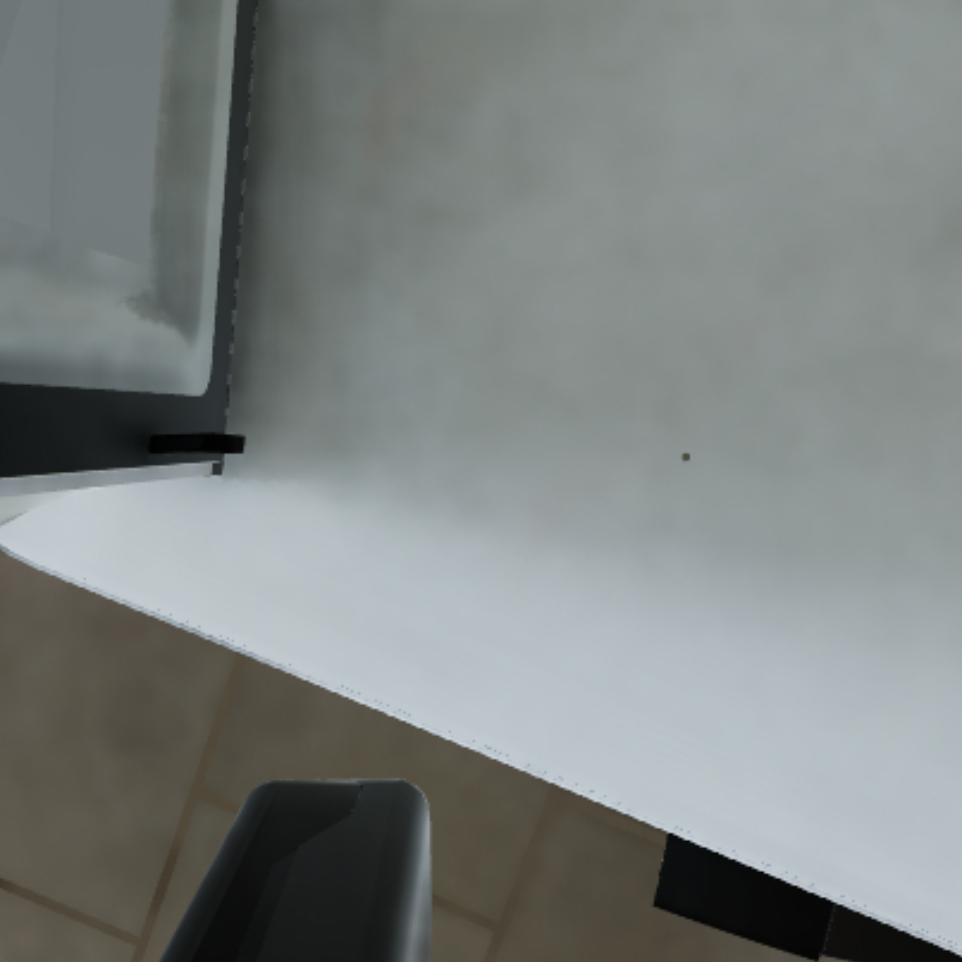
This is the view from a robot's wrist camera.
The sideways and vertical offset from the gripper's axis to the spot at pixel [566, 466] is 26 millimeters to the right and 31 millimeters down.
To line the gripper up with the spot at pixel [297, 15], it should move 69 millimeters to the left and 124 millimeters up.
